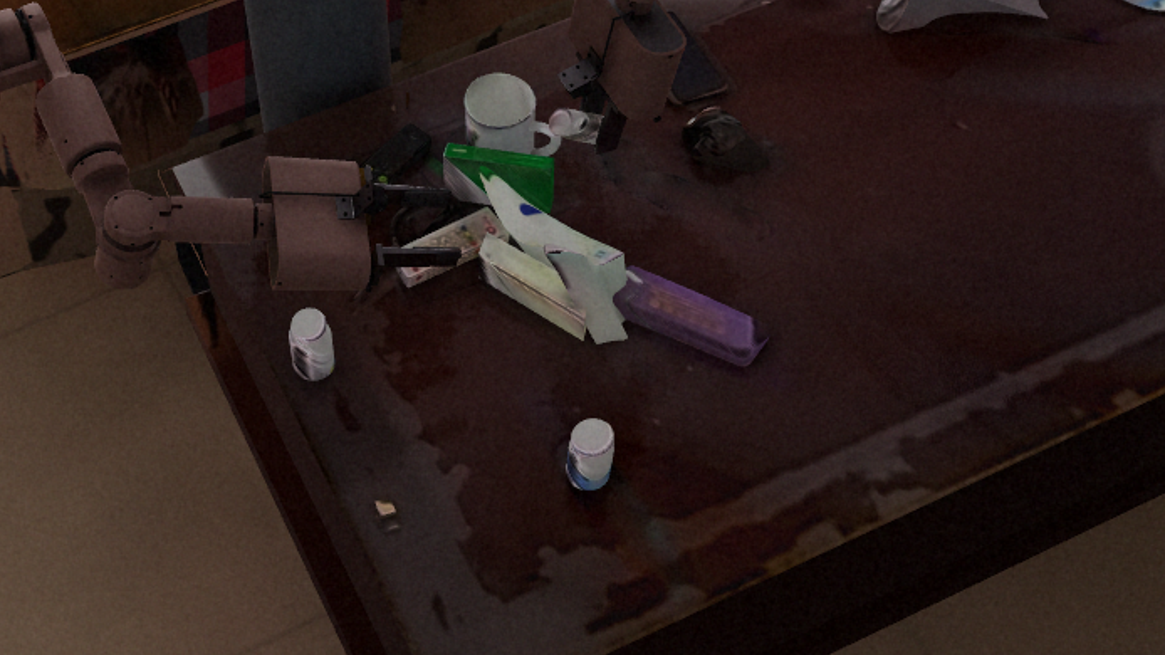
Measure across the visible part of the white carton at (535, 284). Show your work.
Physical span ≈ 14.0 cm
Opposite edges: (480, 251), (585, 315)
Apparent span = √((585 - 480)² + (315 - 251)²) = 123 px
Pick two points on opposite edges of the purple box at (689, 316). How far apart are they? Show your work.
Physical span ≈ 16.2 cm
Opposite edges: (620, 288), (761, 347)
Apparent span = √((761 - 620)² + (347 - 288)²) = 153 px
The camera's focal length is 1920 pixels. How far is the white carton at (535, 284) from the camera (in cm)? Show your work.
Distance = focal length × physical span / apparent span = 1920 × 14.0 / 123 = 218.5 cm
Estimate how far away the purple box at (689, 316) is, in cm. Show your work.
Distance = focal length × physical span / apparent span = 1920 × 16.2 / 153 = 203.3 cm
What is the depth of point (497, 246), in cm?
213.6
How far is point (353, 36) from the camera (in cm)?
233.1
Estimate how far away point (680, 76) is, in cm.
232.6
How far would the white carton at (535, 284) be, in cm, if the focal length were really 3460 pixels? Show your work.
Distance = focal length × physical span / apparent span = 3460 × 14.0 / 123 = 393.8 cm
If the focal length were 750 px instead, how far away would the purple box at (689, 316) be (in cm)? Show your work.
Distance = focal length × physical span / apparent span = 750 × 16.2 / 153 = 79.4 cm
